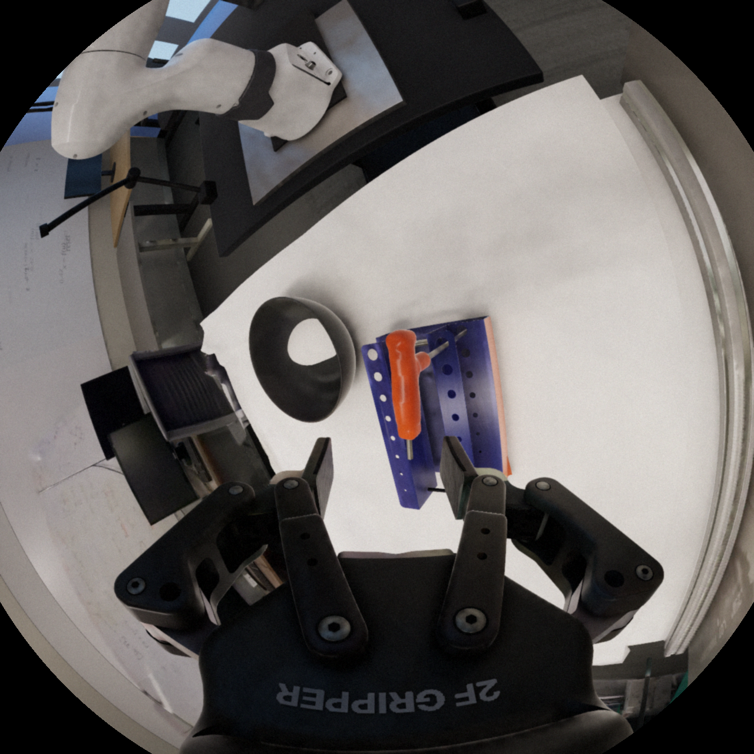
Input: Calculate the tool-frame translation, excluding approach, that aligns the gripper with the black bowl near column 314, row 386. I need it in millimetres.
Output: Left: 98 millimetres, then down: 54 millimetres
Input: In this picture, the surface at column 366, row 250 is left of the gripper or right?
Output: Left
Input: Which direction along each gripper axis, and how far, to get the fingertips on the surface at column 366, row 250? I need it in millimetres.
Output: Left: 17 millimetres, then up: 132 millimetres, then forward: 237 millimetres
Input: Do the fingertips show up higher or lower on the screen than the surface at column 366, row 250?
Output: Lower
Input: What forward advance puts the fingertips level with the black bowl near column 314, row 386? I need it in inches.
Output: 11.6 inches
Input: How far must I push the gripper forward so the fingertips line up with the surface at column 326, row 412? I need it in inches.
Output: 9.6 inches
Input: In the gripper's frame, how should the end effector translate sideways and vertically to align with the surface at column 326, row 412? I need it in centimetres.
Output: Left: 7.2 centimetres, then down: 7.5 centimetres
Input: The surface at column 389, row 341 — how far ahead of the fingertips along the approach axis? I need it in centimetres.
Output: 5.3 centimetres
